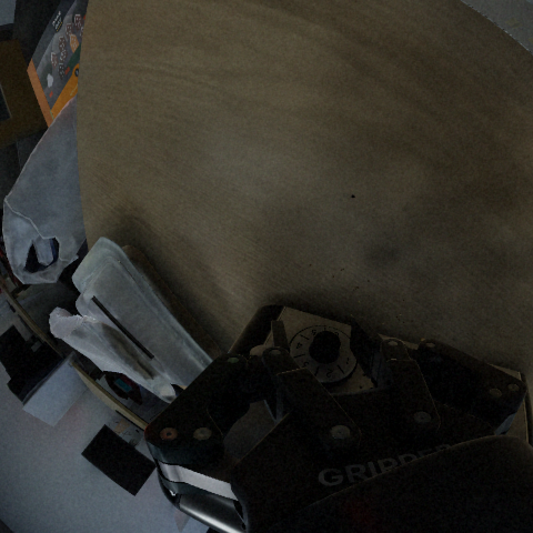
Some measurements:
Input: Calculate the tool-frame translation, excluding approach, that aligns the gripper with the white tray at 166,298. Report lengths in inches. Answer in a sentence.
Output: To line the gripper up with the white tray at 166,298 in its own frame, it should move 5.6 in to the left and 0.9 in down.
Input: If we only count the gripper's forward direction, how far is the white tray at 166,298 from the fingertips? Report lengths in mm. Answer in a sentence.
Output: The forward offset of the white tray at 166,298 from the gripper's fingertips along the gripper's axis is 134 mm.
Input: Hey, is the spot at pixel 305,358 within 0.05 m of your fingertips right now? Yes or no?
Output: yes
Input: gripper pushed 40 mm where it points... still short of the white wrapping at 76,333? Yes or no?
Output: yes
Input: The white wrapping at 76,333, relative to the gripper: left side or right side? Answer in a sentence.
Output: To line up with the white wrapping at 76,333, the gripper must shift left.
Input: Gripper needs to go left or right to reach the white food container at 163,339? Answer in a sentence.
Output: With respect to the fingers, the white food container at 163,339 is located on the left.
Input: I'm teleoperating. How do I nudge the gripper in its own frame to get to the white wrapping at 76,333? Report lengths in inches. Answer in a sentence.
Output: The fingertips will meet the white wrapping at 76,333 after a gripper-frame move of 8.9 in to the left, 1.7 in down and 2.5 in forward.
